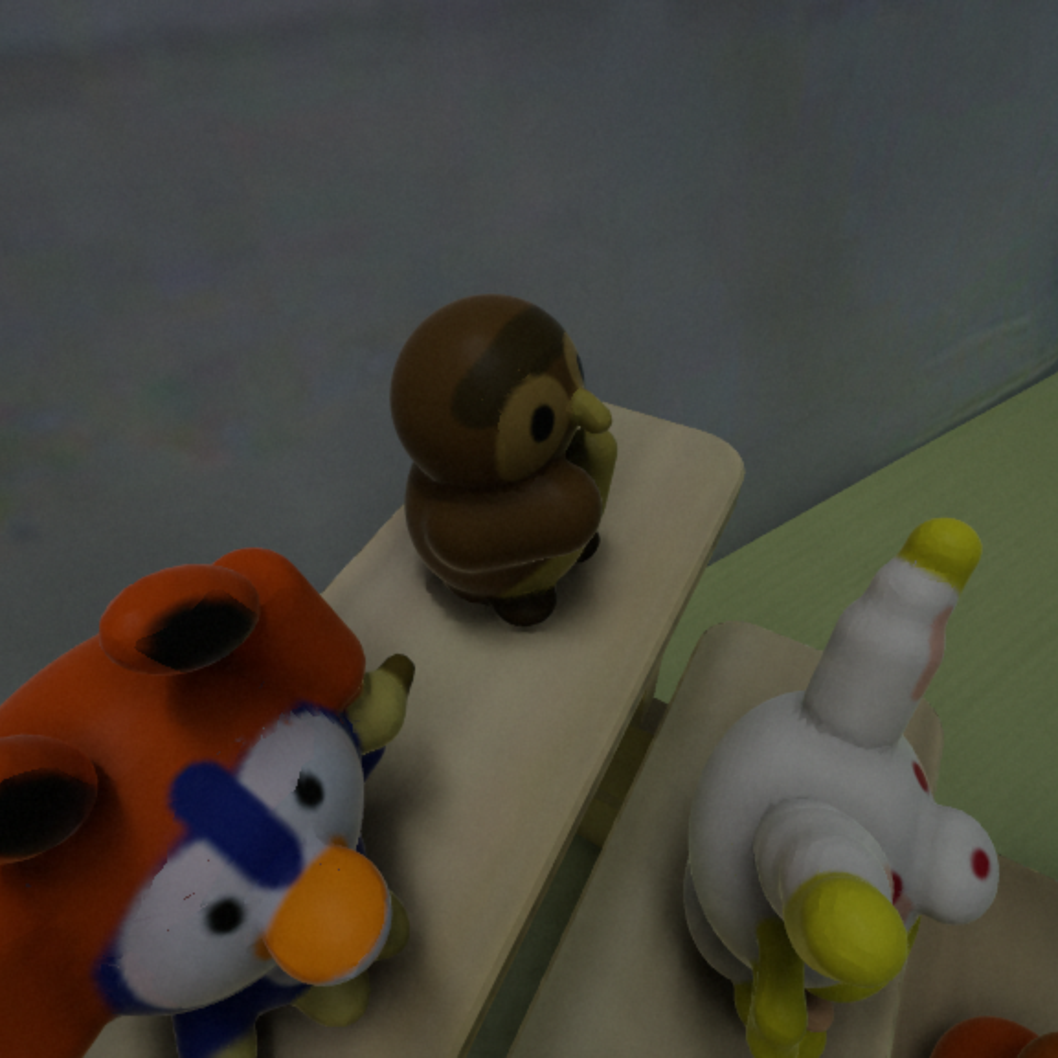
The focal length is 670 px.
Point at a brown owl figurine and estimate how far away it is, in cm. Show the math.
Position in the image: (476, 502)
Edges: (484, 294), (531, 626)
Size in the image = √((531 − 484)² + (626 − 294)²) = 335 px
Actual size ≈ 4.7 cm
Distance = focal length × actual size ÷ size in the image = 670 × 4.7 ÷ 335 = 9.4 cm
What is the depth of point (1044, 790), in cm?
22.3
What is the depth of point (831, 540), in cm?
30.0
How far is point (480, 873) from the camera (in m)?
0.079
